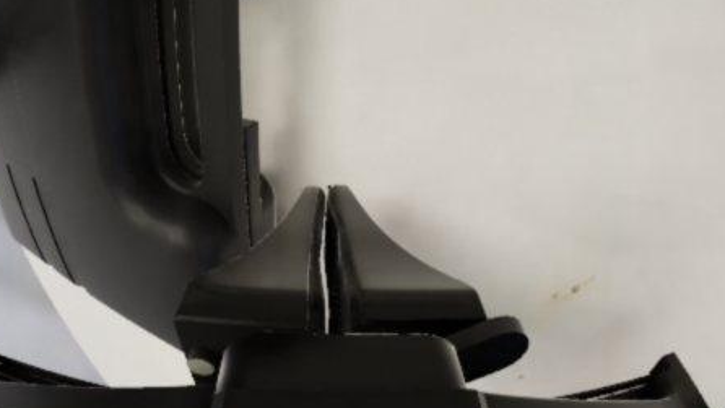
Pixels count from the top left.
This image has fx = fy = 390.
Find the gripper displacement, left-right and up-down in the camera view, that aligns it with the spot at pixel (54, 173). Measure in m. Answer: left: 0.118 and up: 0.003
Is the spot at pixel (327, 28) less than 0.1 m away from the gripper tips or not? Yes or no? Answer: Yes.
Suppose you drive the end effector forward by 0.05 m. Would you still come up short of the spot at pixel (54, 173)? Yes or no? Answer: No.
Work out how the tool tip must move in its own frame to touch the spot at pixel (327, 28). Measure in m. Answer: right: 0.001, up: 0.053 and forward: 0.035
